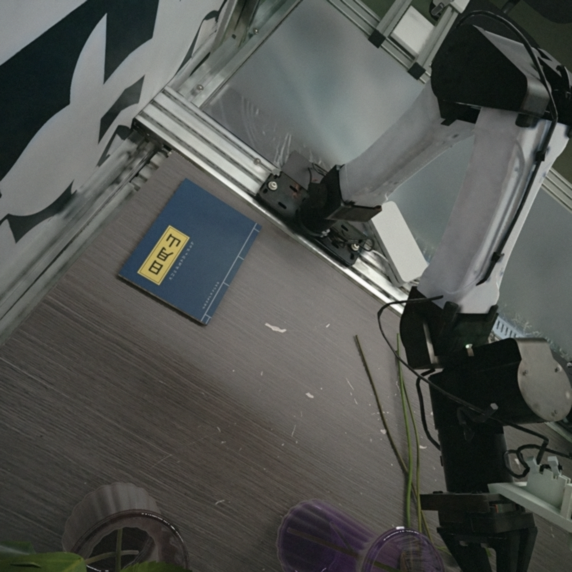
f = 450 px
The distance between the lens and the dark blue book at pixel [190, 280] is six hundred forty-two millimetres.
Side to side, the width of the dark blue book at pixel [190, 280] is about one hundred thirty-eight millimetres.
